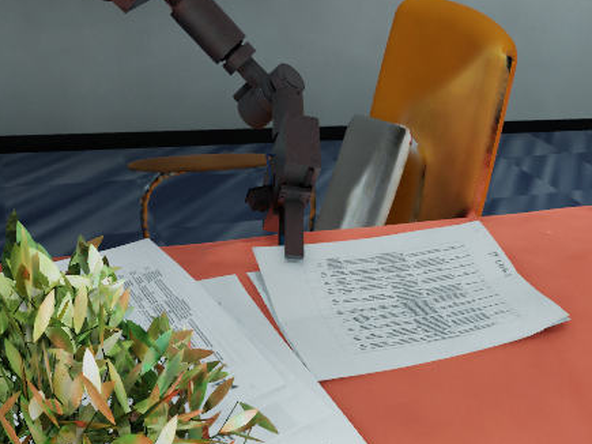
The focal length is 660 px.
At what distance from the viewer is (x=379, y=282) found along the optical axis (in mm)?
789

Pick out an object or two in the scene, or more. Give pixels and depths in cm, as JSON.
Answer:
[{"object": "chair", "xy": [418, 124], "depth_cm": 119.6}]

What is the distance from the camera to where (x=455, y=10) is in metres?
1.118

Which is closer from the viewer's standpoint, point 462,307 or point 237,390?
point 237,390

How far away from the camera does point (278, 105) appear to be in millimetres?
917

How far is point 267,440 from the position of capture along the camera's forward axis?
547 millimetres

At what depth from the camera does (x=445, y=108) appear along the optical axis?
111.5cm

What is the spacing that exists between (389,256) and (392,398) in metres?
0.245

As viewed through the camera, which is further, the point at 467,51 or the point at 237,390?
the point at 467,51

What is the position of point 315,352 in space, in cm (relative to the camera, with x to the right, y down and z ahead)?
(2.0, 13.4, 67.0)

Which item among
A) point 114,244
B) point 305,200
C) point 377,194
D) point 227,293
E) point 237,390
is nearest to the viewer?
point 237,390

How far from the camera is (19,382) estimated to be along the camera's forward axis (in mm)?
336

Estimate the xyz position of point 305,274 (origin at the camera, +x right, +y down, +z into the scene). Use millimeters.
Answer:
(12, 62, 775)

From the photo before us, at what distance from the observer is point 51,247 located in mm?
2333

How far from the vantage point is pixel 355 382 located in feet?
2.091

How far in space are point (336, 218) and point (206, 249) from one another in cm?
47.1

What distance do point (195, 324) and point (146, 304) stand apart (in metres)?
0.070

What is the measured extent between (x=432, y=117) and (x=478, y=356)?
22.56 inches
